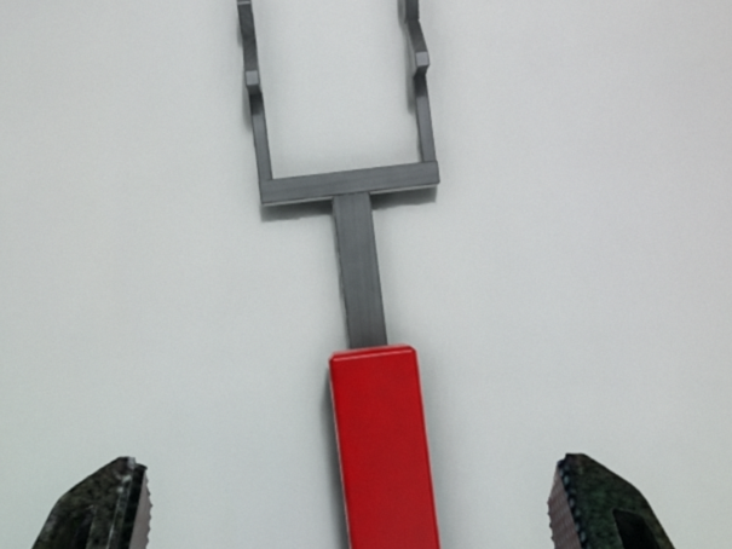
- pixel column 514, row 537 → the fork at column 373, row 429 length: 0.04m
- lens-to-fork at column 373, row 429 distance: 0.19m
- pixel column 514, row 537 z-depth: 0.20m
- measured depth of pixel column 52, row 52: 0.20m
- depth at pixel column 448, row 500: 0.20m
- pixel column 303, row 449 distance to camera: 0.20m
